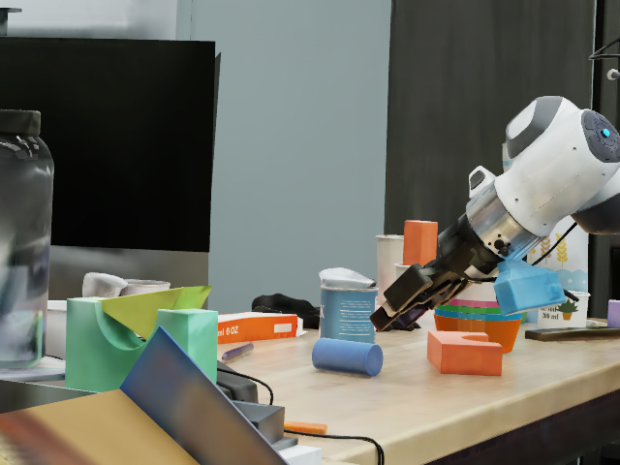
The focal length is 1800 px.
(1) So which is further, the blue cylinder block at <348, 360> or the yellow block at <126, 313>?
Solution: The blue cylinder block
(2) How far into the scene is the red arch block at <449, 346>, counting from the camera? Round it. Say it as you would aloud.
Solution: Seven feet
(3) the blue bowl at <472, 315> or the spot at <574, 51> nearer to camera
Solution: The blue bowl at <472, 315>
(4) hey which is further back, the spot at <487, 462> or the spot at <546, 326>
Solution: The spot at <546, 326>
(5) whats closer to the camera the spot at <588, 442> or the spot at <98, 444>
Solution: The spot at <98, 444>
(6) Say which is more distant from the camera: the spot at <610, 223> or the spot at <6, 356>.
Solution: The spot at <610, 223>
